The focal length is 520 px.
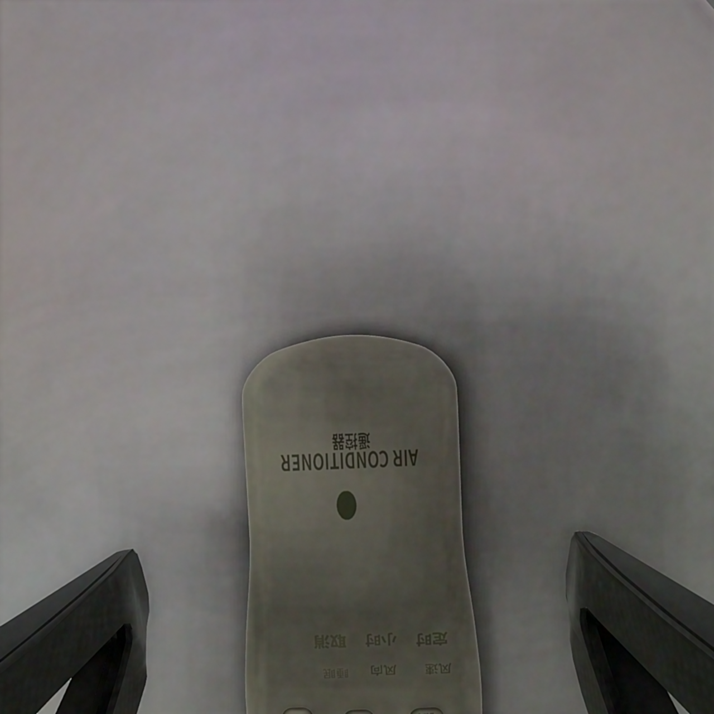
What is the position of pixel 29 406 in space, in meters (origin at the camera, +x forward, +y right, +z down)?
(0.121, -0.076, 0.011)

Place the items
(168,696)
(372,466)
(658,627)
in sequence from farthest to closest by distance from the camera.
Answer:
(168,696) > (372,466) > (658,627)

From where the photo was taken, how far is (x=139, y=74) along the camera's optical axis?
117 mm

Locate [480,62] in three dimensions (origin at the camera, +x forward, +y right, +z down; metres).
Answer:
(0.117, 0.028, -0.066)

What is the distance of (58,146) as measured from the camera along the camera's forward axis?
0.118 m

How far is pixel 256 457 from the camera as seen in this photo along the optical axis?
105mm

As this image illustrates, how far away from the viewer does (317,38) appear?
0.382 feet

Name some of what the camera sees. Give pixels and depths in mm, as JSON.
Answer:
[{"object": "grey remote", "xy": [312, 446], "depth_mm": 104}]

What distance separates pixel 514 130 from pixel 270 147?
0.180 ft

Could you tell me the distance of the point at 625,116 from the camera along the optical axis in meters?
0.117

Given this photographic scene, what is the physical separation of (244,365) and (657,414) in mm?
96

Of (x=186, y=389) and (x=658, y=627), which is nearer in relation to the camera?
(x=658, y=627)

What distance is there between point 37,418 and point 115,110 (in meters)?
0.072

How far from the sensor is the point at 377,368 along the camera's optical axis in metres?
0.103

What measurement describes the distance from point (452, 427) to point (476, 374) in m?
0.020

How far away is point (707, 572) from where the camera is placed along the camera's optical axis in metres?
0.123

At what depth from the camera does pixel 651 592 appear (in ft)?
0.230

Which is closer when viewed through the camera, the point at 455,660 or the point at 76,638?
the point at 76,638
